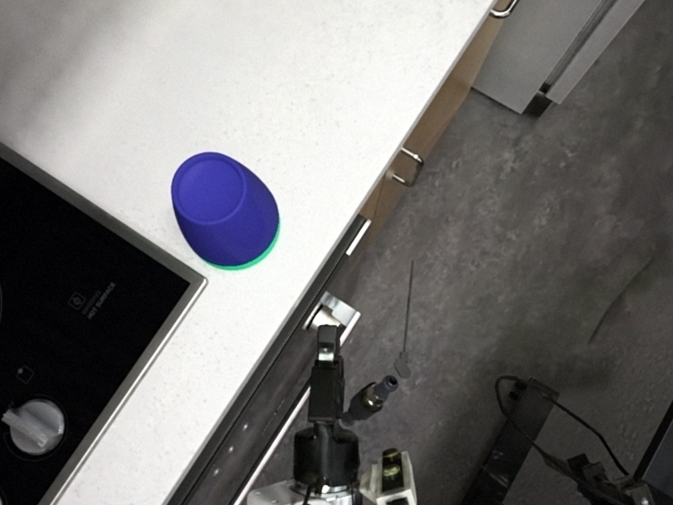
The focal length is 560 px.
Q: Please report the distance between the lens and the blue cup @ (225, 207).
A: 372 mm
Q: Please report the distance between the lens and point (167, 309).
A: 440 mm
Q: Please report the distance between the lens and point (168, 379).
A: 436 mm
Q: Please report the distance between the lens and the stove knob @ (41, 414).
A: 418 mm
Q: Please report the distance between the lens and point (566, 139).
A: 1408 mm
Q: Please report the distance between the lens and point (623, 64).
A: 1448 mm
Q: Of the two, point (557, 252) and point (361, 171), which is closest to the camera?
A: point (361, 171)
